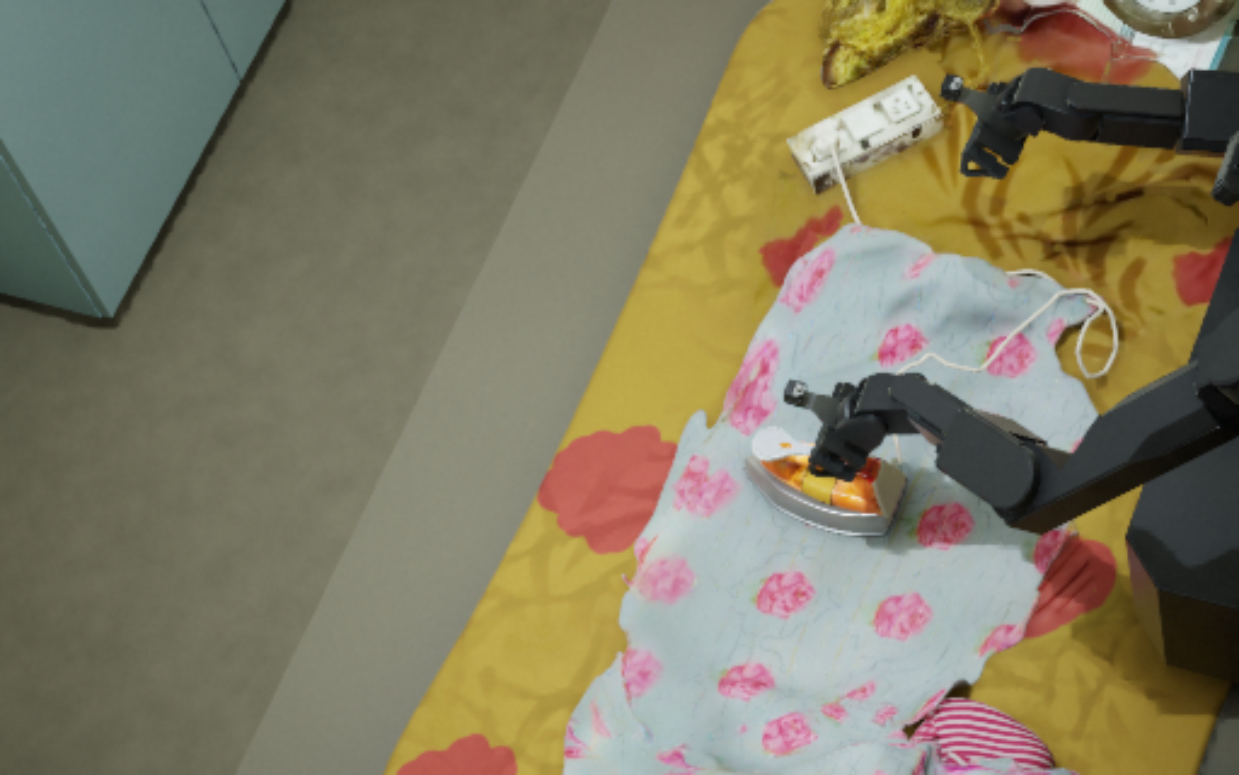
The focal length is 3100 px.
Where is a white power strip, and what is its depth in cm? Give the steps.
Position in the image: (886, 115)
Edge pixels: (799, 169), (933, 100)
Apparent span = sqrt((933 - 799)**2 + (169 - 100)**2) = 151 px
Physical span ~ 22.3 cm
Depth = focal length * physical span / apparent span = 3100 * 22.3 / 151 = 457.8 cm
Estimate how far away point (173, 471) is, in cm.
454.7
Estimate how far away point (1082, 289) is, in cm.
435.0
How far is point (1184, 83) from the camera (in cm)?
404.5
